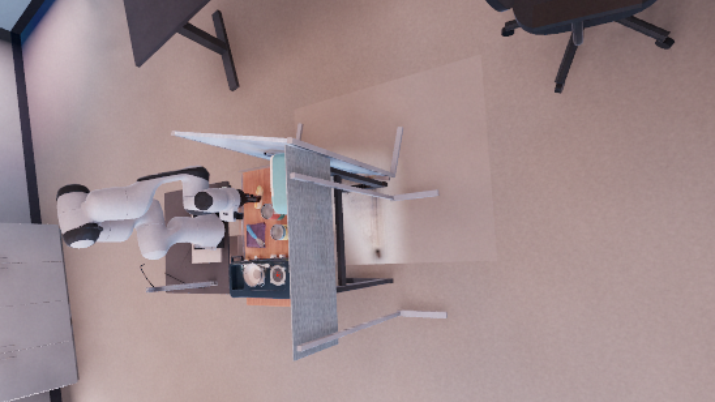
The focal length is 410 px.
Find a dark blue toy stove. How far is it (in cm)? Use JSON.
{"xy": [239, 287], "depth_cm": 182.5}
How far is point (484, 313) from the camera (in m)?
1.933
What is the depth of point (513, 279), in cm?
187.0
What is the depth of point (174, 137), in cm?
330.7
